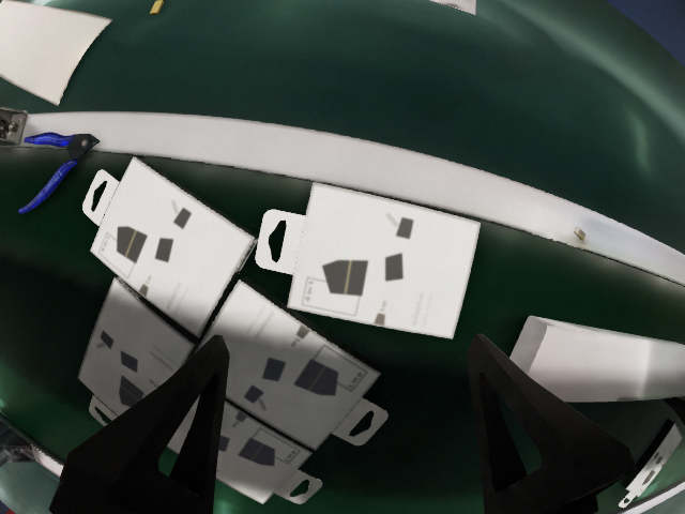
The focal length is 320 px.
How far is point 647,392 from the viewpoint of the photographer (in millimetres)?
215

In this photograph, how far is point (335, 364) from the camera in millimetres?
241

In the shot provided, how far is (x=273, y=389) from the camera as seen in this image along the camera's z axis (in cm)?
24.2

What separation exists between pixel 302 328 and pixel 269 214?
8.8cm

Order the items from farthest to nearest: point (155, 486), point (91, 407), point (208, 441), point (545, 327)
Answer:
point (91, 407) > point (545, 327) > point (208, 441) > point (155, 486)

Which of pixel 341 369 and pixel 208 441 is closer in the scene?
pixel 208 441

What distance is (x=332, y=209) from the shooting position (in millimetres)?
232

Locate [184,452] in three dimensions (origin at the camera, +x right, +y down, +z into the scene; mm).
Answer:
(-58, 72, 95)

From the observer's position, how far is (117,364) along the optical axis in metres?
0.237

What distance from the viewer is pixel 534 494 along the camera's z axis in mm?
64

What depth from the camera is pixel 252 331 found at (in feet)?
0.779

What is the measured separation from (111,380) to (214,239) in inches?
7.12

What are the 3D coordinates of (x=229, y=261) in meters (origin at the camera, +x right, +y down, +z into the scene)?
(-0.085, 0.004, 0.233)

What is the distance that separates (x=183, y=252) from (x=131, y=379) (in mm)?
136

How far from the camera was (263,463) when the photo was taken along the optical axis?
0.812ft

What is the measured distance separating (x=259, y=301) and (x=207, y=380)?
5.36 inches
